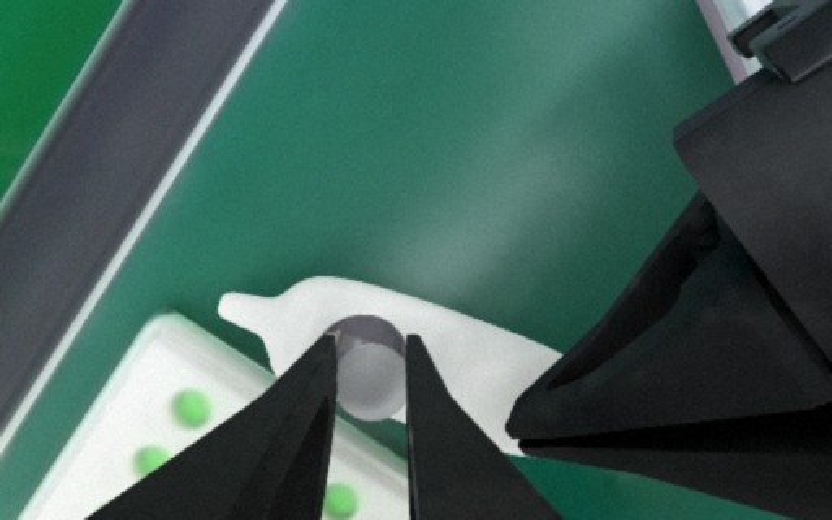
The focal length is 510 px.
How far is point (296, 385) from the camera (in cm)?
9.7
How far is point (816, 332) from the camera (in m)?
0.07
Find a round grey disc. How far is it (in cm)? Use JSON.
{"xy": [381, 392], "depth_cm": 13.1}
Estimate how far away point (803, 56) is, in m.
0.06
